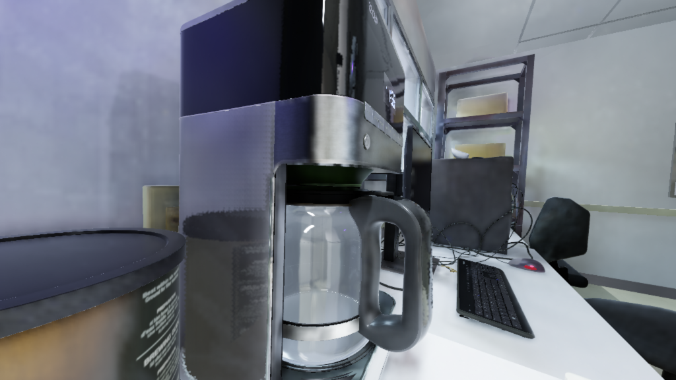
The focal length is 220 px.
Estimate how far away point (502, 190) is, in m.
1.100
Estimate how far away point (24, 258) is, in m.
0.135
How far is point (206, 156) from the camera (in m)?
0.197
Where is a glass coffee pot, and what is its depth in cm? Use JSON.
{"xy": [321, 278], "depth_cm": 18.9}
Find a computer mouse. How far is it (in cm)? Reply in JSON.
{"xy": [533, 264], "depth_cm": 89.6}
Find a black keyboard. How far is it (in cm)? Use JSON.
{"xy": [500, 311], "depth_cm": 57.8}
